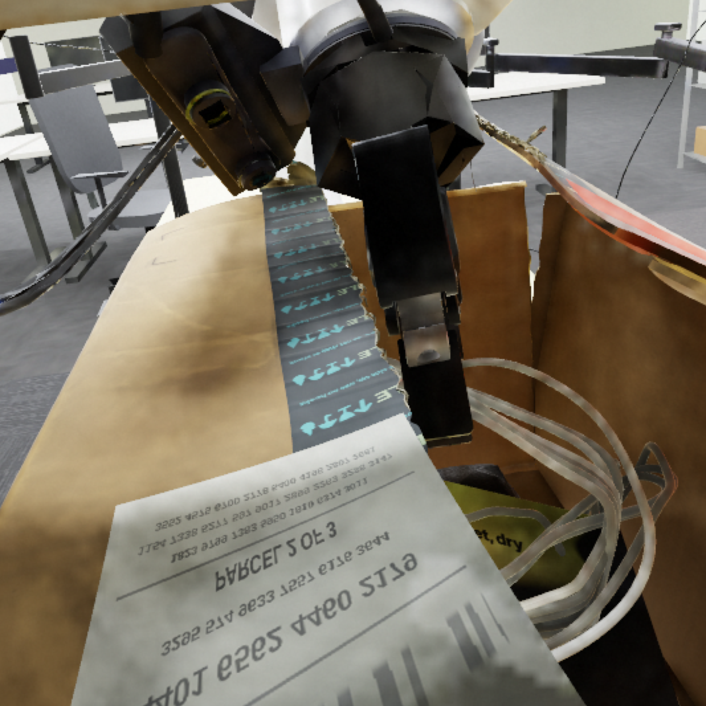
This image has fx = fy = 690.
(1) In this picture, how far from the camera is the white coil at (554, 613)? Use centimeters. A rough figure will do. Don't use digits.
Solution: twenty-two centimetres
(2) Is pixel (122, 627) further away from the camera than pixel (301, 441)?
Solution: no
(3) What depth does the camera see pixel (341, 48) at? Use centimeters. A rough figure will do. Don't use digits.
Solution: twenty-eight centimetres
